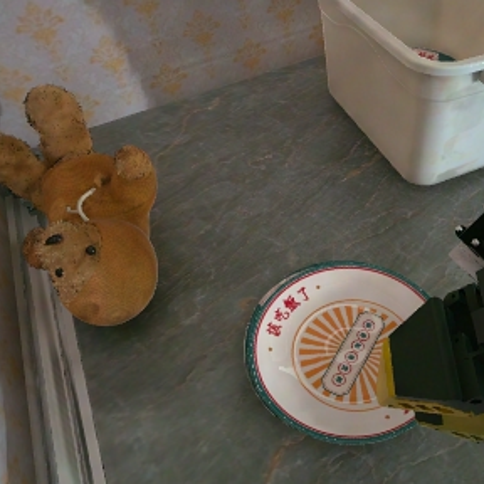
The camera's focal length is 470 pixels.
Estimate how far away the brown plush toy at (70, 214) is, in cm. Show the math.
Actual size ≈ 17.8 cm
Opposite edges: (25, 260), (137, 147)
Size in pixels = √((137 − 25)² + (260 − 147)²) = 159 px
Depth = focal length × actual size ÷ size in pixels = 470 × 17.8 ÷ 159 = 52.6 cm
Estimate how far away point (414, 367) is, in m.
0.245
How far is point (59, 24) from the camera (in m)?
0.627
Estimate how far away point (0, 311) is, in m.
0.546
